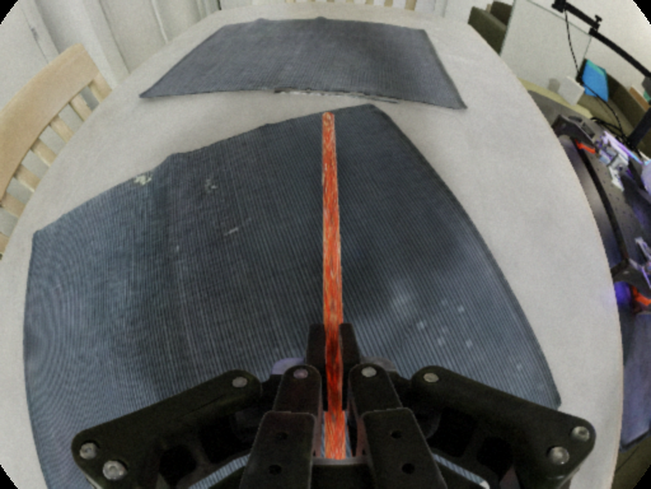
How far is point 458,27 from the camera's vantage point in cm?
47.1

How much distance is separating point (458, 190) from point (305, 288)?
0.151 m

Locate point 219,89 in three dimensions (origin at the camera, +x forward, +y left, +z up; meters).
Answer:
(0.285, 0.134, 0.195)

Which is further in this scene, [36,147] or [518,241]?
[36,147]

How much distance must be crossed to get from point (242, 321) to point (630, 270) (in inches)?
14.67

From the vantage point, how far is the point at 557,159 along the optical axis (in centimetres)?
23.8

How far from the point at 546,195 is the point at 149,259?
1.207ft

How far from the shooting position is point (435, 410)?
2.53 inches

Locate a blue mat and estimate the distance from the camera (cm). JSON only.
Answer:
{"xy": [412, 56], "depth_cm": 33.3}

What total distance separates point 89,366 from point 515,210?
376 millimetres

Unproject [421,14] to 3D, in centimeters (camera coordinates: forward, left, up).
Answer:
(50.2, -25.4, 60.7)

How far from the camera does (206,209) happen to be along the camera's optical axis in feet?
0.647

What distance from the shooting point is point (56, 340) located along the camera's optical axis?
0.140 m

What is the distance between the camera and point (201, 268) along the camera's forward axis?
17.4cm

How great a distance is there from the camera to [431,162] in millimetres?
223

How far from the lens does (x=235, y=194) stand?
0.668 feet

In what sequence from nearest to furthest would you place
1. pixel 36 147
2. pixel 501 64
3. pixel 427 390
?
pixel 427 390 < pixel 36 147 < pixel 501 64

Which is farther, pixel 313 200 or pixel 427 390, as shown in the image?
pixel 313 200
